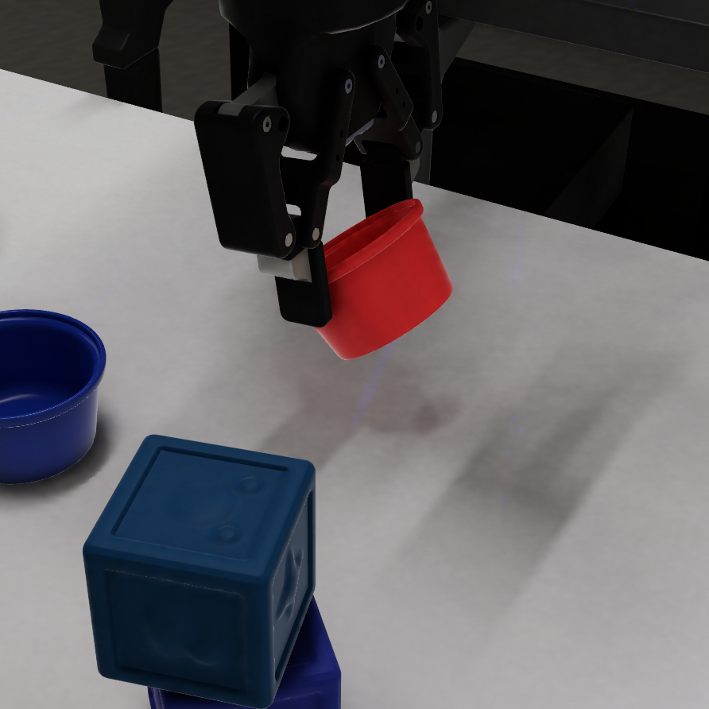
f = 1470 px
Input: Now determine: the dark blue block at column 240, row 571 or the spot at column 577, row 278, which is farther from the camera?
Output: the spot at column 577, row 278
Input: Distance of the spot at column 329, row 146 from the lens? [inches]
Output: 21.9 inches
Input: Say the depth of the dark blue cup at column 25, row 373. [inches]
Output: 25.1 inches
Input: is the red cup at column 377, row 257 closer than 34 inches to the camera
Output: yes
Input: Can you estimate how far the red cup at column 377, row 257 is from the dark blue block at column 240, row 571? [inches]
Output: 8.3 inches
